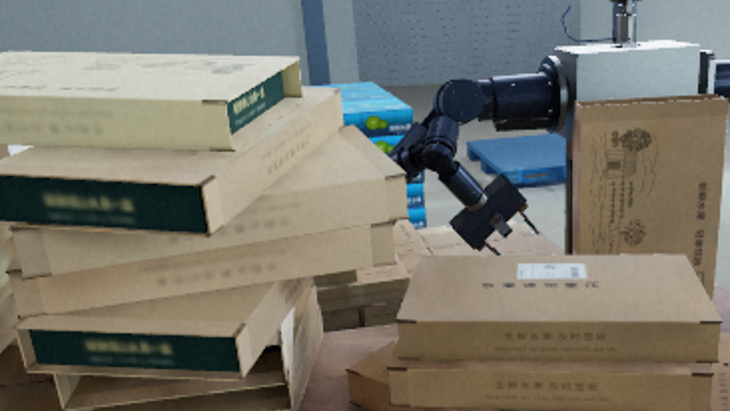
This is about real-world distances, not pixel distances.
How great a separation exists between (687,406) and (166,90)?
0.931 m

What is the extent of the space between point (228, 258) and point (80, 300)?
0.206 m

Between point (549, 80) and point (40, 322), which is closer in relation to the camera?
point (40, 322)

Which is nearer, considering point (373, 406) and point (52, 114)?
point (52, 114)

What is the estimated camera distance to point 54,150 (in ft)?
3.509

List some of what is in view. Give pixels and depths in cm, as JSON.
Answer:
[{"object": "cardboard box", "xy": [473, 380], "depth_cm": 120.3}, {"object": "stacked box", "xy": [354, 244], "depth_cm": 113.0}]

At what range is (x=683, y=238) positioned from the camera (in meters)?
1.562

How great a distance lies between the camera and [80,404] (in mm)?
1103

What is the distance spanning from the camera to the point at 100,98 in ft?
3.437

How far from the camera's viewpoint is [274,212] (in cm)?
108.1

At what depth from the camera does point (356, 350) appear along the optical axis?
163.0 cm

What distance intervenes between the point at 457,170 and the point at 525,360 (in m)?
0.459

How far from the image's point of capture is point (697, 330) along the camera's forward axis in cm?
112.6

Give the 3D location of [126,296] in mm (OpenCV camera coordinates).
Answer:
(-332, 131, 1086)

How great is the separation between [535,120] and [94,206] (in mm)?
1021

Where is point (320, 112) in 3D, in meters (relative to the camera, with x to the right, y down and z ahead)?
(-0.070, -0.156, 1.281)

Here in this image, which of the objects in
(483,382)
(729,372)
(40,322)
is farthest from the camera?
(729,372)

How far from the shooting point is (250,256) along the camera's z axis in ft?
3.624
